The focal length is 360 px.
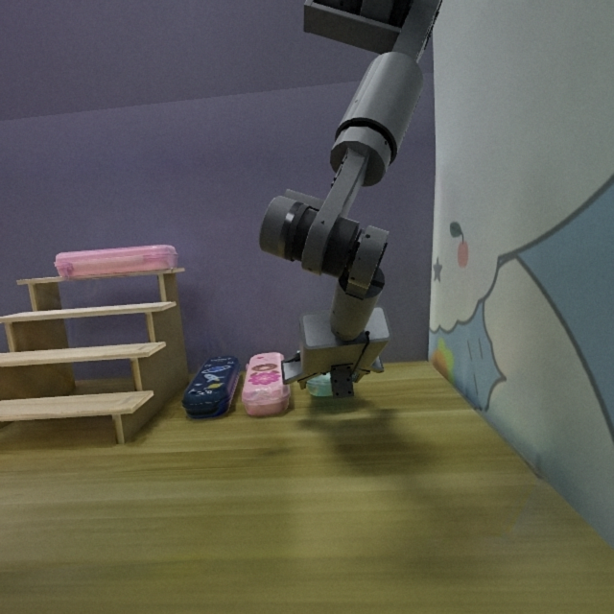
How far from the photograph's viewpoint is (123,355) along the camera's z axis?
0.535 meters

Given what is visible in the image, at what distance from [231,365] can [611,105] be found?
61.2cm

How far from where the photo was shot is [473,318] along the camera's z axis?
0.534 meters

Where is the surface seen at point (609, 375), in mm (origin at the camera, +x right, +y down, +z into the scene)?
(246, 56, 289)

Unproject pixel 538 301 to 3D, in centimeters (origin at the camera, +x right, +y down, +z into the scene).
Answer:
(24.7, -0.6, 37.8)

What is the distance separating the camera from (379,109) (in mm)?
291

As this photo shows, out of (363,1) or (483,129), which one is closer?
(363,1)

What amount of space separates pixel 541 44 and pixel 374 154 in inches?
9.74

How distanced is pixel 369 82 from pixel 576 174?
20.3 cm

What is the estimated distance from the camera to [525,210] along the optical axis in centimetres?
39.9

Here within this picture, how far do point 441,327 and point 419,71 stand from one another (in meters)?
0.452

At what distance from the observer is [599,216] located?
0.297m

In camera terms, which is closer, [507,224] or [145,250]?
[507,224]

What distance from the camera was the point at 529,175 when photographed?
391mm

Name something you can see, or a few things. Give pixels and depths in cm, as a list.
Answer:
- wooden tiered rack (33, 389): 63.6 cm
- pink pencil case (91, 257): 63.5 cm
- dark blue pencil case (205, 385): 57.0 cm

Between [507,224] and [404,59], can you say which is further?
[507,224]

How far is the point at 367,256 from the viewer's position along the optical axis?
0.252 meters

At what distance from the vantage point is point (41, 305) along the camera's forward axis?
26.37 inches
